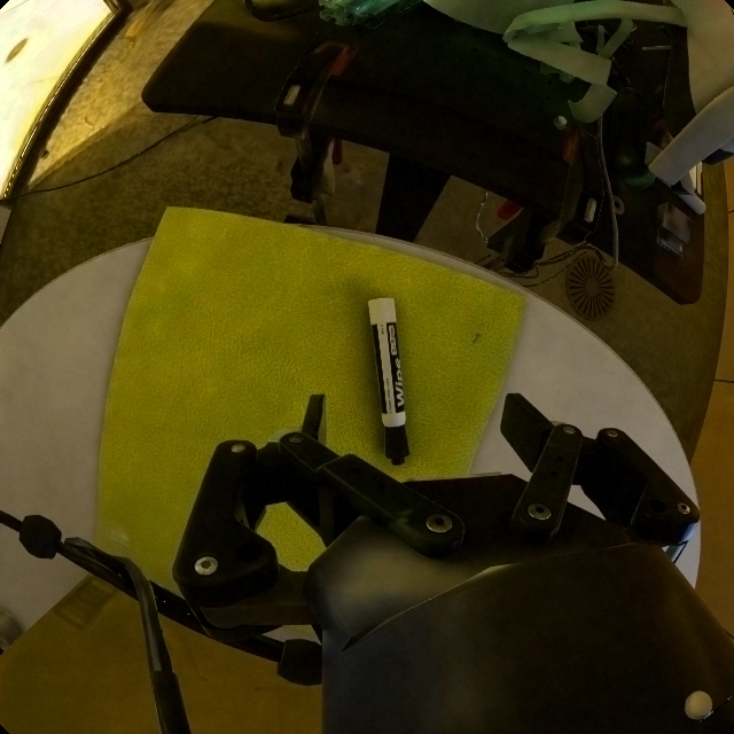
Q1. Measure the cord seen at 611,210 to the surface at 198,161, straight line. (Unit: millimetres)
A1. 1171

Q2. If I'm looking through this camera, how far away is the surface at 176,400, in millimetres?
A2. 259

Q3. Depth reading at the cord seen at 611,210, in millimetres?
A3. 223

